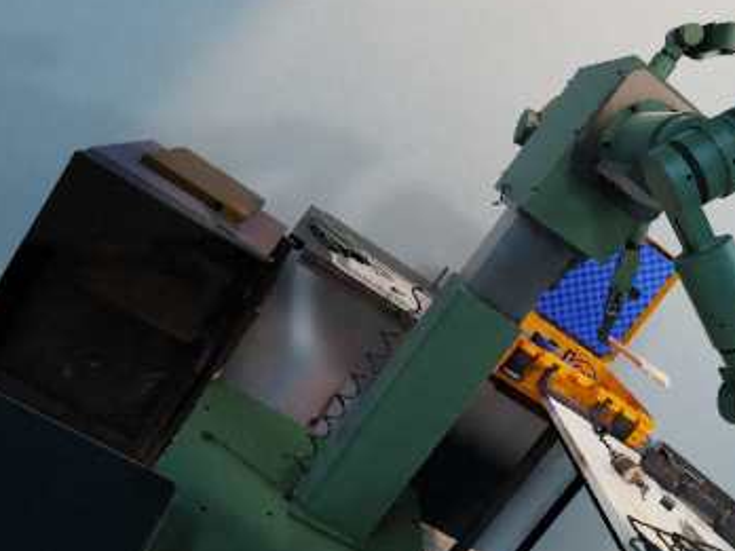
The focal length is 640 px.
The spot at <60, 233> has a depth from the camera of 1.4 m.
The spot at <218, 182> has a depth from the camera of 1.7 m.
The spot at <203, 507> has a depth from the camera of 1.1 m.
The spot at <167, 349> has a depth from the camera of 1.5 m.
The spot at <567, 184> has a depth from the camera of 1.0 m.
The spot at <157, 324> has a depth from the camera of 1.4 m.
